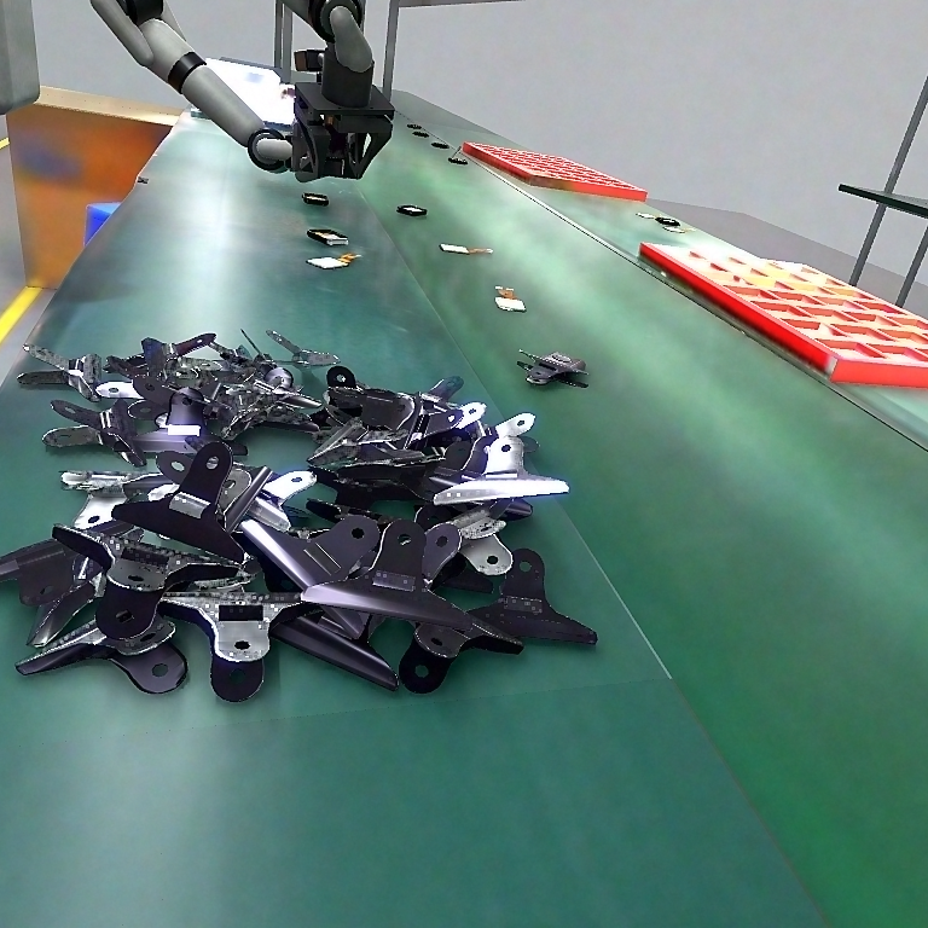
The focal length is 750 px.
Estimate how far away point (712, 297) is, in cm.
105.9
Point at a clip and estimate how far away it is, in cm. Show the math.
Pixel: (203, 498)
Opposite edges: (178, 541), (214, 441)
Size in pixels = √((214 - 178)² + (541 - 441)²) = 106 px
Real size ≈ 4.7 cm
Distance = focal length · real size / size in pixels = 750 · 4.7 / 106 = 33.3 cm
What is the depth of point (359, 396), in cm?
52.0
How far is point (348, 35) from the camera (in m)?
0.80
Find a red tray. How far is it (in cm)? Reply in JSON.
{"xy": [815, 313], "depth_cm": 105.8}
